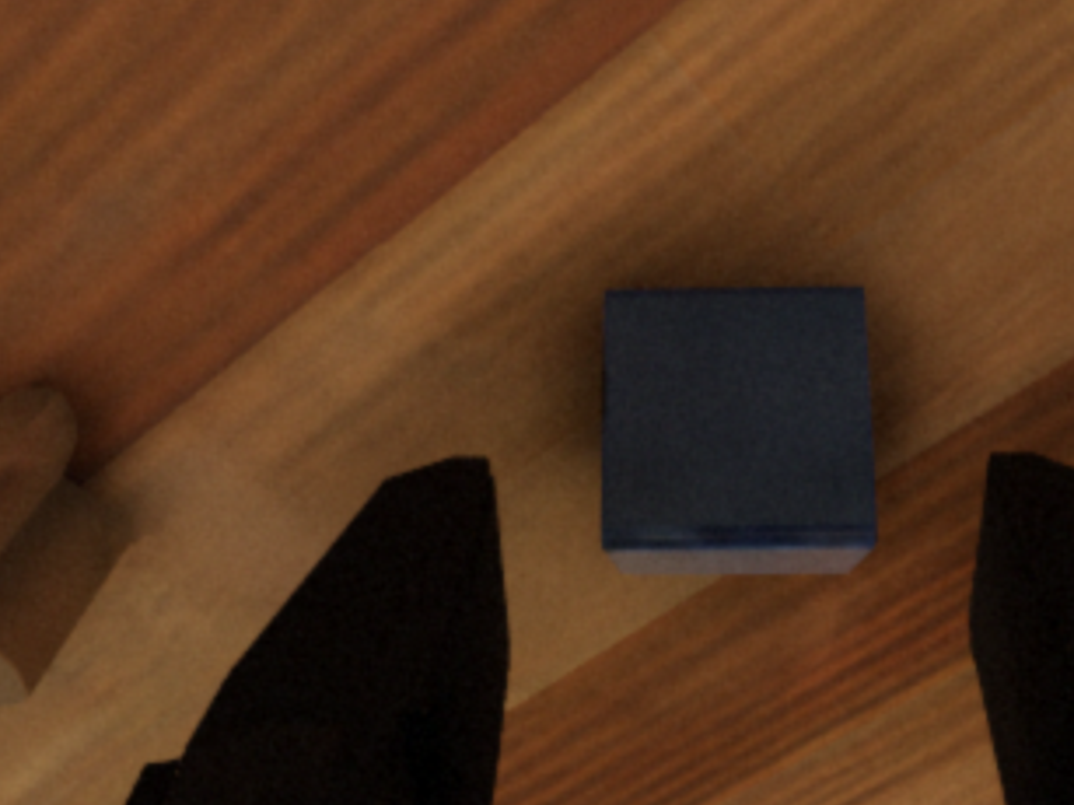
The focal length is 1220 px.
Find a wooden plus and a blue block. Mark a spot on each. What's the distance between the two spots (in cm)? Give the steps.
Wooden plus: pixel (26, 547), depth: about 13.7 cm
Blue block: pixel (687, 372), depth: about 13.2 cm
Gap in the image plane: about 7.7 cm
Depth gap = 13.7 - 13.2 = 0.5 cm
Distance = sqrt(gap in the image plane^2 + depth gap^2) = sqrt(7.7^2 + 0.5^2) = 7.7 cm
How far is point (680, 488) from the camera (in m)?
0.128
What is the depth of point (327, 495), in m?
0.149
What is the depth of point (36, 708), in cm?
16.5
